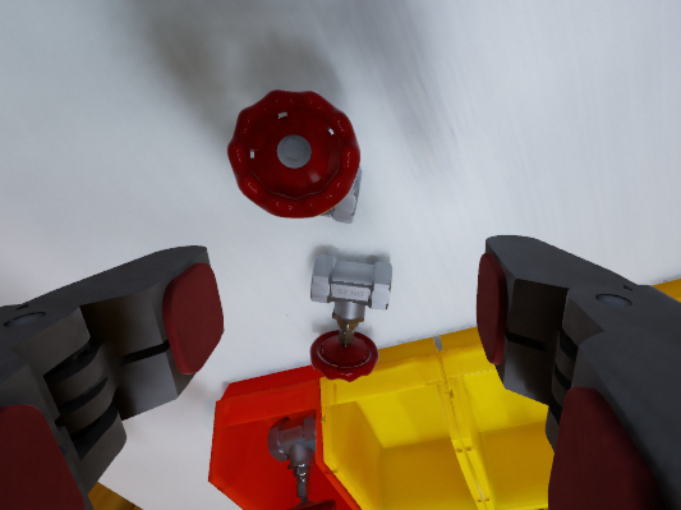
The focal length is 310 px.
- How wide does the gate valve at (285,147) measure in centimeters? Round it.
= 6
